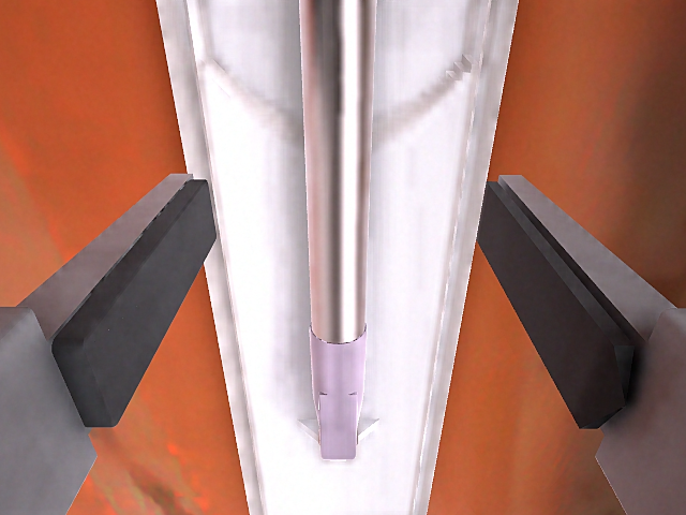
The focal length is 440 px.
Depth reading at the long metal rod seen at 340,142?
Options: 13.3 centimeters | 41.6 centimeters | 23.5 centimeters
13.3 centimeters
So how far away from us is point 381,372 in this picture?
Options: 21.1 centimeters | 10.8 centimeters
21.1 centimeters
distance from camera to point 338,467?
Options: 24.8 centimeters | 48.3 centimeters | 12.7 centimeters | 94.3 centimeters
24.8 centimeters
